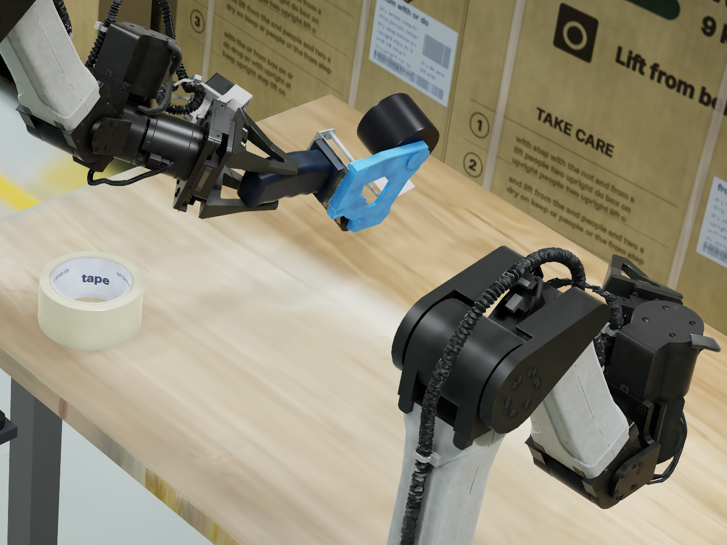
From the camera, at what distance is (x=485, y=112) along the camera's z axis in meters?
3.001

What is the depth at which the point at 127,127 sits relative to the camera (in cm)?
201.5

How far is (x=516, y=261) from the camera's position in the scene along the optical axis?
1.487m

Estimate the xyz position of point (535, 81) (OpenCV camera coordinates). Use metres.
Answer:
(0.235, -0.262, 2.918)

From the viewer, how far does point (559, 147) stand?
293.4cm

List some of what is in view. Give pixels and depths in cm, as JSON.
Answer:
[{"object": "cream tape roll", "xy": [122, 286], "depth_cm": 211.0}]

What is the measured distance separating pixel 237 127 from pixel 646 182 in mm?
931

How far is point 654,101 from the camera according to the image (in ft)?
9.165

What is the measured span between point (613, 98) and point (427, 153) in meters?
0.709

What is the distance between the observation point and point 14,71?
1.906m

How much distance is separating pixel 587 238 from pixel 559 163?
0.369ft

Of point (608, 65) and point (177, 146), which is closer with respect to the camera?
point (177, 146)

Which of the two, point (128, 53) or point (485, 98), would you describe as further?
point (485, 98)

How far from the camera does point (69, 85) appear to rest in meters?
1.928

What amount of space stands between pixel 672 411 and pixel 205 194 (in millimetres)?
597

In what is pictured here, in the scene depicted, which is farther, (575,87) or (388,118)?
(575,87)

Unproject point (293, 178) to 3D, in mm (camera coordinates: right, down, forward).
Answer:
(-69, -93, 2104)

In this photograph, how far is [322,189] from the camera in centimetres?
215.4
